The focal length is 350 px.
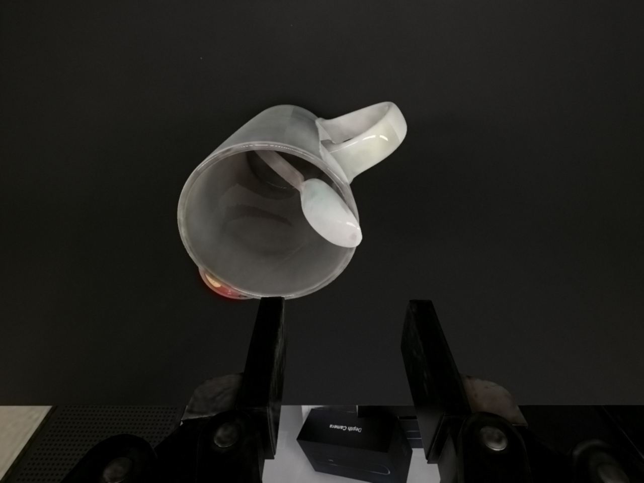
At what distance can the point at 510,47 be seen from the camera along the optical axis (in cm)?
24.1

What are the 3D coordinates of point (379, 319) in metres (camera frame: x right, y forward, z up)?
(0.060, 0.370, -0.081)

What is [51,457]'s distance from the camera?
75.4 cm

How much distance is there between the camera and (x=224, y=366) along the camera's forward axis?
404 mm

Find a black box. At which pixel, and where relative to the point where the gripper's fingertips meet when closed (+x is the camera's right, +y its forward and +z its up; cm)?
(343, 449), offset (3.4, 55.3, -36.8)

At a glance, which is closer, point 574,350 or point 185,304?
point 185,304

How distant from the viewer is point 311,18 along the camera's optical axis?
0.23 metres

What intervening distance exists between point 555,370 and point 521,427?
16.78 inches

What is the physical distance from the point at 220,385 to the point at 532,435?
6.9 centimetres

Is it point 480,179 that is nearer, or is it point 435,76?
point 435,76

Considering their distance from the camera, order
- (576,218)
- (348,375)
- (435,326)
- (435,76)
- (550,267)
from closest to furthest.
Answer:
1. (435,326)
2. (435,76)
3. (576,218)
4. (550,267)
5. (348,375)

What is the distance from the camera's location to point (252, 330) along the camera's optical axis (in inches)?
14.80

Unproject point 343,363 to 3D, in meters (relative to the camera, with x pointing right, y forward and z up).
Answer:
(0.025, 0.404, -0.139)

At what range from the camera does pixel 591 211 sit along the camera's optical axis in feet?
1.01

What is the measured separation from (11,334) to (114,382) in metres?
0.12

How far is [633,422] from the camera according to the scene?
0.84 meters

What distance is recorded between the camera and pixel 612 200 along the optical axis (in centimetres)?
30.2

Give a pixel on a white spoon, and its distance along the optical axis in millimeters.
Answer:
(329,207), 164 millimeters

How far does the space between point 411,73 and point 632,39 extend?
5.86 inches
